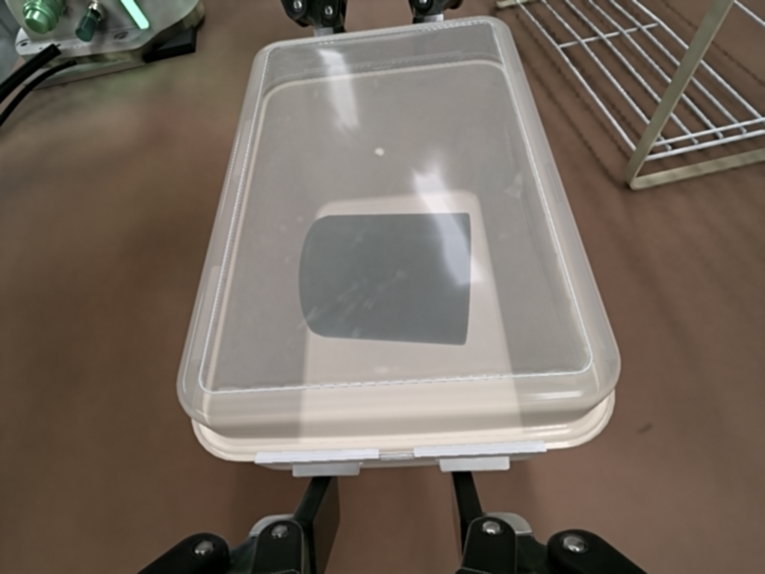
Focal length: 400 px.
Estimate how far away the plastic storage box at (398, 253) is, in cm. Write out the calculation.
Actual size ≈ 13.4 cm
Edge pixels: (200, 279), (578, 231)
Apparent size = √((578 - 200)² + (279 - 231)²) = 381 px
Distance = focal length · actual size / apparent size = 400 · 13.4 / 381 = 14.1 cm
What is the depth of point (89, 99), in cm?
45.6
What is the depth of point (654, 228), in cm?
29.1
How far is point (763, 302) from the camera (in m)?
0.255
